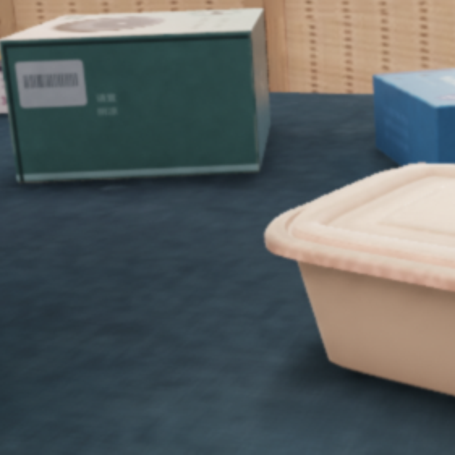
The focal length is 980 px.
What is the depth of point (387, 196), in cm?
39.3
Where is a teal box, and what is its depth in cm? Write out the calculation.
Pixel: (120, 112)
Edges: (6, 101), (268, 89)
Apparent size = sqrt((268 - 6)^2 + (101 - 89)^2) = 262 px
True size: about 18.0 cm
Distance from the camera = focal length * true size / apparent size = 980 * 18.0 / 262 = 67.3 cm
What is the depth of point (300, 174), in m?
0.656
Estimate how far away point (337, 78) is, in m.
1.449
